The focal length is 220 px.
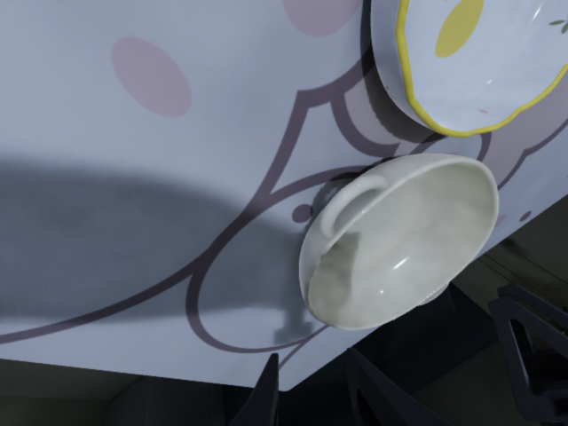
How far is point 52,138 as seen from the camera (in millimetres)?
105

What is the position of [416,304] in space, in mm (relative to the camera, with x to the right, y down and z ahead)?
(138, 95, 231)

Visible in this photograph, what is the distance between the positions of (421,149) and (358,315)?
16.7 cm

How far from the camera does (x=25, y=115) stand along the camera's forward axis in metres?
0.10

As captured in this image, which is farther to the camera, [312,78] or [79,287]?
[79,287]

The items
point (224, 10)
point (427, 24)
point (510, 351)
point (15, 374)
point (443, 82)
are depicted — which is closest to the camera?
point (224, 10)

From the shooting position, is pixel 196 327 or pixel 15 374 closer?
pixel 196 327

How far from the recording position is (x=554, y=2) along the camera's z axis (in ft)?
0.44

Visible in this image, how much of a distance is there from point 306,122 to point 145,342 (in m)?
0.23

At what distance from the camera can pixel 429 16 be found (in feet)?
0.41

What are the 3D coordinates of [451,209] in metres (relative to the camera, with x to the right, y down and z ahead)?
(0.157, -0.003, 0.209)

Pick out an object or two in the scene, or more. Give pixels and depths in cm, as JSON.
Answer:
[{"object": "cream bowl", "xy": [367, 259], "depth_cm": 24.0}]

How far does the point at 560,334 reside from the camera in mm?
157

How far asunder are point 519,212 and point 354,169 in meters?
0.30

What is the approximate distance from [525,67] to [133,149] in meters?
0.25

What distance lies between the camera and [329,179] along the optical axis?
17.0cm

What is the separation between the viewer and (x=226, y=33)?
0.10 m

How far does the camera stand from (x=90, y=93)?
10.1cm
